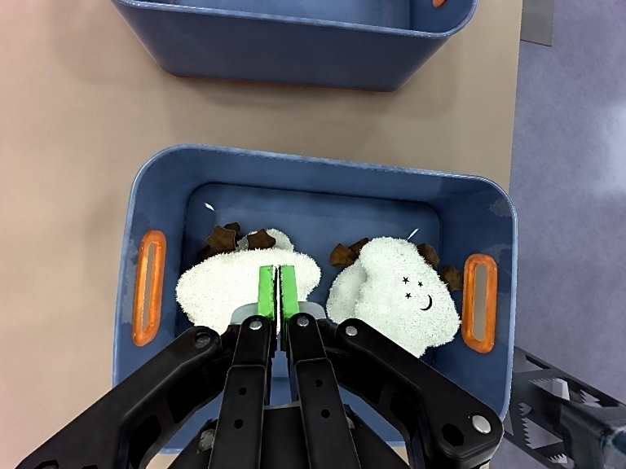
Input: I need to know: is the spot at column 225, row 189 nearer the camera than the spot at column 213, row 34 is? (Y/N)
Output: N
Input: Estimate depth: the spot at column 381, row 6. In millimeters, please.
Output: 300 mm
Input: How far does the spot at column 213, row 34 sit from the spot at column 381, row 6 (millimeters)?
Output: 189 mm
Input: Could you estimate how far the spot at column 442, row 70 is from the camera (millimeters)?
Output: 319 mm
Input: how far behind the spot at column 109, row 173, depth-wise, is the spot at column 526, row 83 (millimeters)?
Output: 1104 mm
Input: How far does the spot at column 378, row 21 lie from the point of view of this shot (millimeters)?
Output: 299 mm
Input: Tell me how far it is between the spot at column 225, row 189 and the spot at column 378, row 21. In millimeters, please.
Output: 234 mm
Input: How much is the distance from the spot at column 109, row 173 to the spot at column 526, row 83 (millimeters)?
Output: 1758 mm
